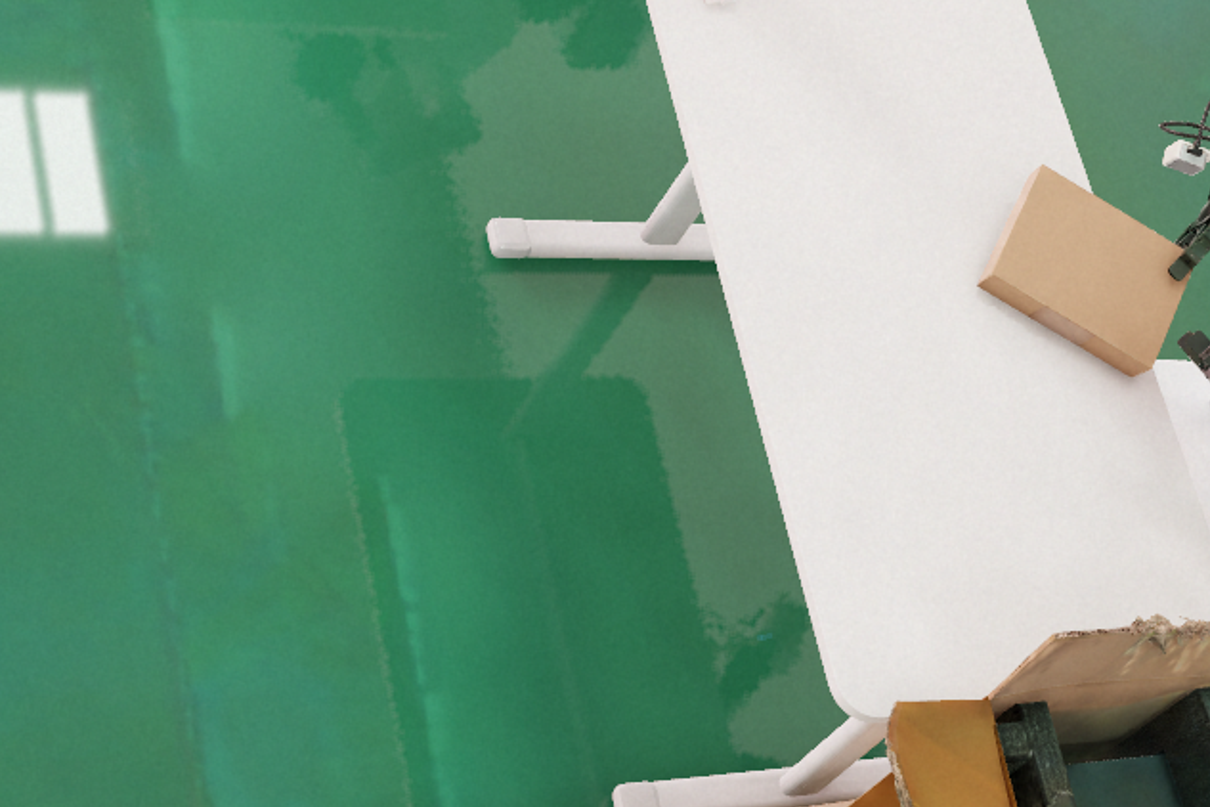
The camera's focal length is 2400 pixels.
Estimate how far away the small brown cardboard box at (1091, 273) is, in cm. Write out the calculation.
Actual size ≈ 24.9 cm
Opposite edges: (1005, 222), (1171, 322)
Apparent size = sqrt((1171 - 1005)^2 + (322 - 222)^2) = 194 px
Depth = focal length * actual size / apparent size = 2400 * 24.9 / 194 = 308.0 cm
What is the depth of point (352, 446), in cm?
334.5
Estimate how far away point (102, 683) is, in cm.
301.8
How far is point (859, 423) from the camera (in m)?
2.869
